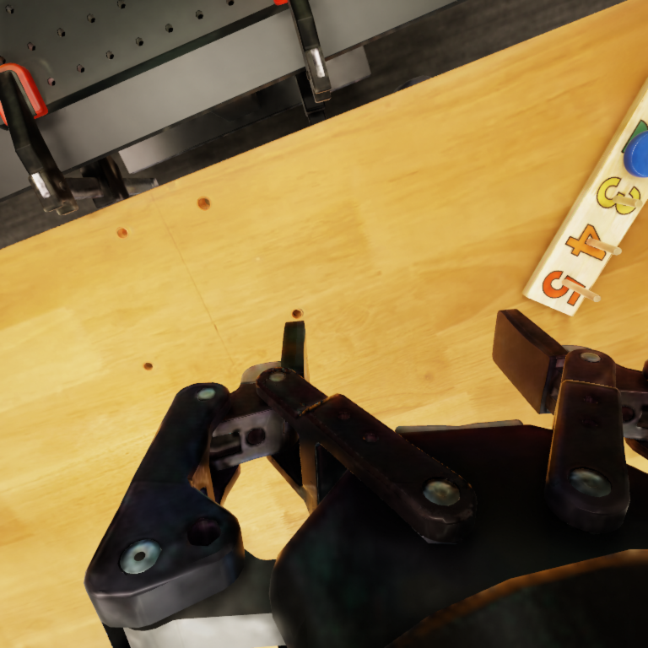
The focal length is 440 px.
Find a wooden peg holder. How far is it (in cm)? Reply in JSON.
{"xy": [585, 220], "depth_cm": 39.6}
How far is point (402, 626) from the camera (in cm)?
6.1
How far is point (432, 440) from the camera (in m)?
0.10
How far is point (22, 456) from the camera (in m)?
0.47
